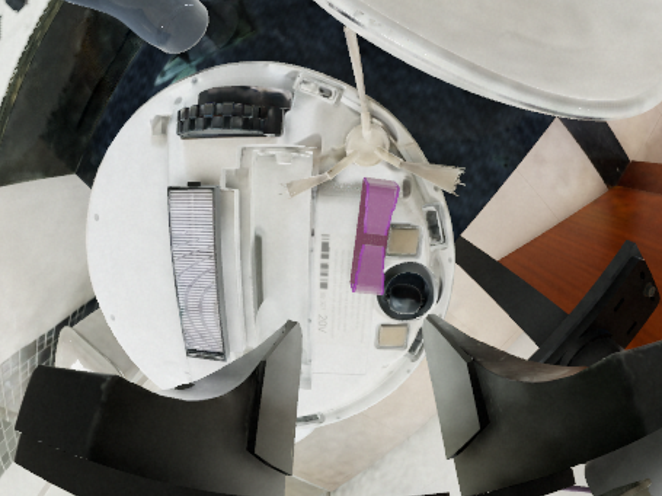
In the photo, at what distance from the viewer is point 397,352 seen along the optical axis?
0.866 feet

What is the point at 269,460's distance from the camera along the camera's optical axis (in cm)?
8.0

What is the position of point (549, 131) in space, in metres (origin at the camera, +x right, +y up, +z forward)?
(0.844, 0.478, 1.010)

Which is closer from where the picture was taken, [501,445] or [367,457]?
[501,445]

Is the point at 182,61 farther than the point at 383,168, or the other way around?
the point at 182,61

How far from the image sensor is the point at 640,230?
708 millimetres

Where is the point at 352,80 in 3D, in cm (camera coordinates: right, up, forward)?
(1.8, 16.0, 28.1)

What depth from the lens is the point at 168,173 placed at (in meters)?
0.234

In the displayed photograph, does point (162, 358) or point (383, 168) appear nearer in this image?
point (383, 168)

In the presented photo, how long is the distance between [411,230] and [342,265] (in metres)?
0.058

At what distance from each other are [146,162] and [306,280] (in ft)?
0.585

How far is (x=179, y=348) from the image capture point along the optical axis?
28.5 centimetres

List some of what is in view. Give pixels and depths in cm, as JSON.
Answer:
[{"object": "purple scrub brush", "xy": [367, 237], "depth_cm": 22.6}, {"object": "pleated filter", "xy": [210, 329], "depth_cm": 25.3}]

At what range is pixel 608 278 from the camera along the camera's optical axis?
19.2 centimetres

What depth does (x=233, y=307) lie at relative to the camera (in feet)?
0.849

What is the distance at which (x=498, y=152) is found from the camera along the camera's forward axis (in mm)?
289

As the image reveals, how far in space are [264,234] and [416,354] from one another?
178mm

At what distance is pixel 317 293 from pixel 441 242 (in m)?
0.107
